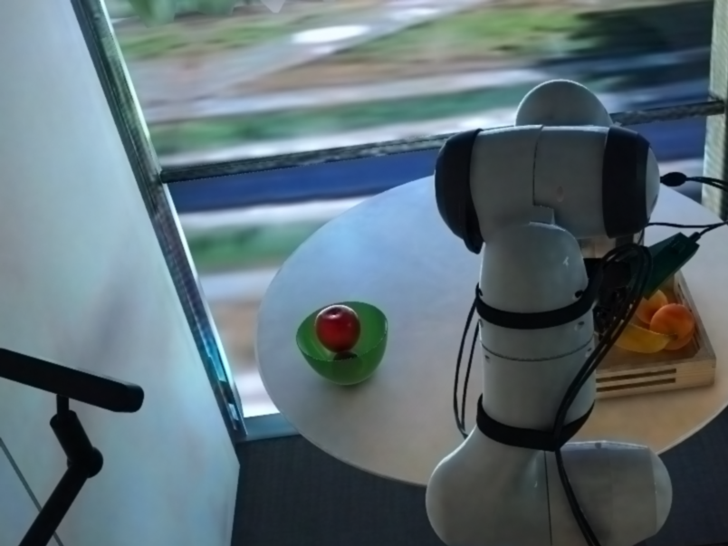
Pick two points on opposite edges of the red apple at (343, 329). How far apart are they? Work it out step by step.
Real span ≈ 7.4 cm
Opposite edges: (315, 329), (360, 329)
Span in pixels = 360 - 315 = 45 px
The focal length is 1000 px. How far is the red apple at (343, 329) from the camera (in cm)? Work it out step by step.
Distance = focal length × real span / span in pixels = 1000 × 7.4 / 45 = 164.4 cm
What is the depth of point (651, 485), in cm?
100.1
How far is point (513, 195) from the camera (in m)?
0.93
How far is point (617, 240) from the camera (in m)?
1.31
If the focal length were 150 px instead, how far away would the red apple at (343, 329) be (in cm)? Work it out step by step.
Distance = focal length × real span / span in pixels = 150 × 7.4 / 45 = 24.7 cm
